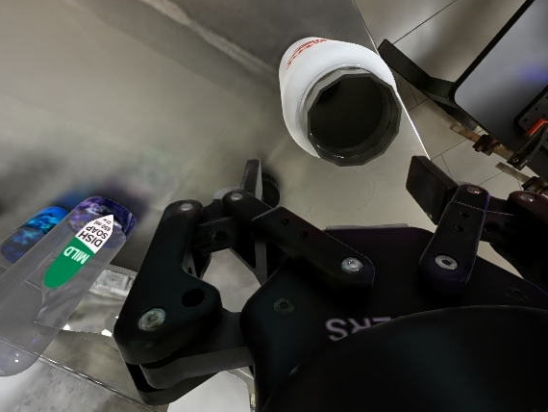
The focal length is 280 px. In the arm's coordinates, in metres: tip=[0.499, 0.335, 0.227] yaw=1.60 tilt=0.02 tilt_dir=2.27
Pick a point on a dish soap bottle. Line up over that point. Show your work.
Dish soap bottle: pixel (16, 325)
Spot straight below the gripper: (299, 88)
Gap right in the image: about -0.299 m
Gap up in the image: about -0.190 m
Image right, in the arm's axes = (cos(yaw), sin(yaw)) = (cos(1.60), sin(1.60)) = (-0.029, 1.000)
Image up, in the arm's axes = (-sin(yaw), cos(yaw)) = (-1.000, -0.029)
Move = gap right * image right + gap up * image up = -0.299 * (-0.029, 1.000) + (-0.190) * (-1.000, -0.029) = (0.199, -0.293) m
Target = tip + move = (0.499, 0.335) + (0.199, -0.293) = (0.698, 0.042) m
Length of the move = sqrt(0.199^2 + (-0.293)^2) = 0.354 m
Lined up to begin with (within 0.02 m)? 0.354 >= 0.02, so no
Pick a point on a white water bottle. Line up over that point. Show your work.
White water bottle: pixel (338, 85)
Spot straight below the gripper: (299, 88)
Gap right in the image: about 0.054 m
Gap up in the image: about 0.004 m
Image right, in the arm's axes = (cos(yaw), sin(yaw)) = (cos(1.60), sin(1.60)) = (-0.029, 1.000)
Image up, in the arm's axes = (-sin(yaw), cos(yaw)) = (-1.000, -0.029)
Move = gap right * image right + gap up * image up = 0.054 * (-0.029, 1.000) + 0.004 * (-1.000, -0.029) = (-0.006, 0.054) m
Target = tip + move = (0.499, 0.335) + (-0.006, 0.054) = (0.493, 0.389) m
Length of the move = sqrt((-0.006)^2 + 0.054^2) = 0.054 m
Lined up to begin with (within 0.02 m)? 0.054 >= 0.02, so no
